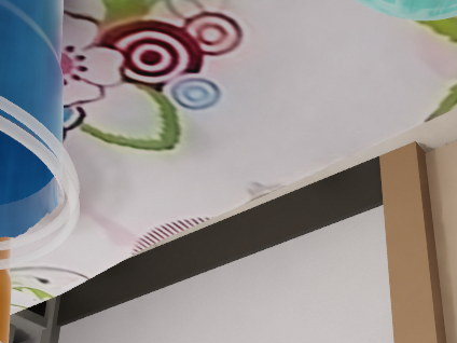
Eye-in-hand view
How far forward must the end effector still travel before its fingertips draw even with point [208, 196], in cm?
Approx. 21.3 cm.
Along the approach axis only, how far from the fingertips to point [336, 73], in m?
0.175 m forward.
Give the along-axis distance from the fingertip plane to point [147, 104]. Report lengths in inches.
Close to 7.2 in.
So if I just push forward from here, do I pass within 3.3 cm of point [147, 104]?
No.
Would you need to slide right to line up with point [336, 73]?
Yes.
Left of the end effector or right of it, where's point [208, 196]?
Left, I think.
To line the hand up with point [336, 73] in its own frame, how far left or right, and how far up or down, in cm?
Move 1.2 cm right and 4.2 cm down.
